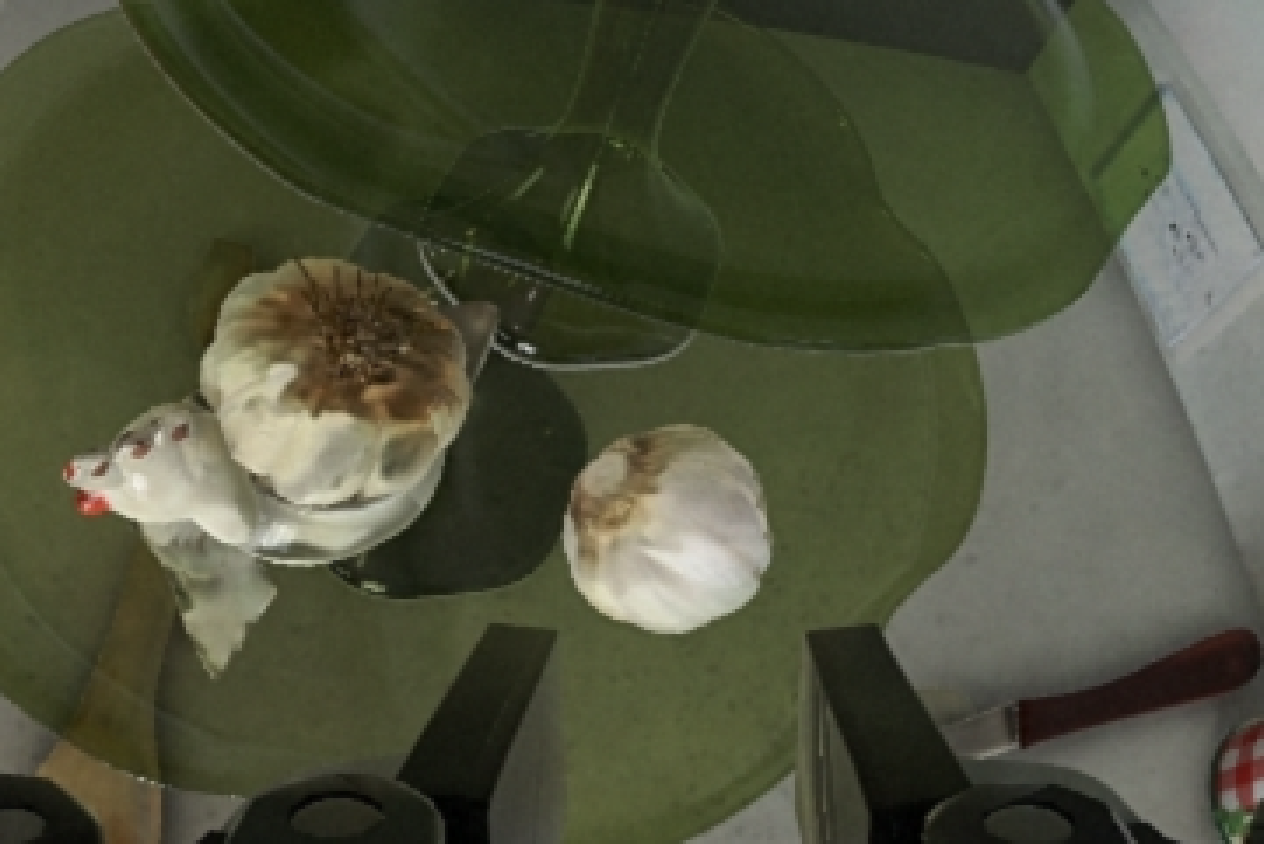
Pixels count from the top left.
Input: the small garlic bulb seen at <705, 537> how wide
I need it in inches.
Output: 1.7in
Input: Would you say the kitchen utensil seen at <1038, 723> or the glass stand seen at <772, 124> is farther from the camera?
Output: the kitchen utensil
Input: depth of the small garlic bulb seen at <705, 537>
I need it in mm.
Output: 193mm
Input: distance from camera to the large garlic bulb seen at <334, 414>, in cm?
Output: 16.5cm
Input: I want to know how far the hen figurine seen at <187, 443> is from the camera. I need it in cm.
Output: 15.9cm
